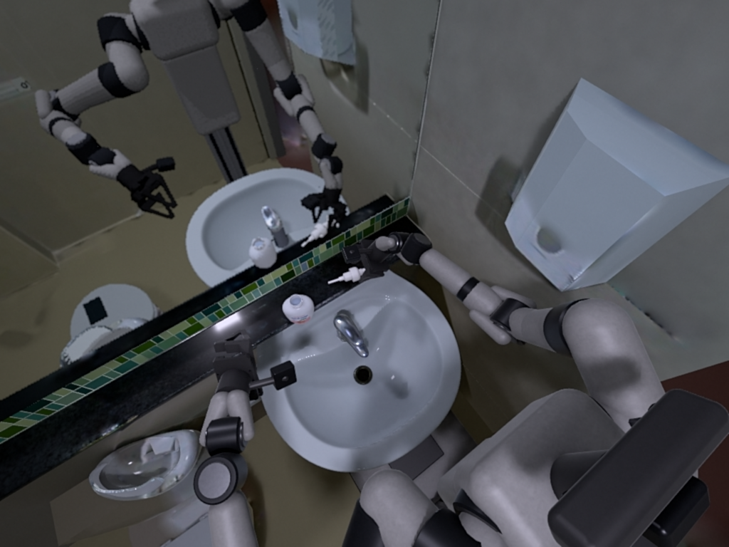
Identify the one closer to the camera: the wall dispenser at pixel (674, 142) or the white soap bottle at pixel (300, 303). the wall dispenser
Who's farther from the camera here, the surface at (320, 62) or the surface at (151, 72)? the surface at (320, 62)
The surface at (149, 65) and the surface at (188, 239): which one is nearer to the camera? the surface at (149, 65)
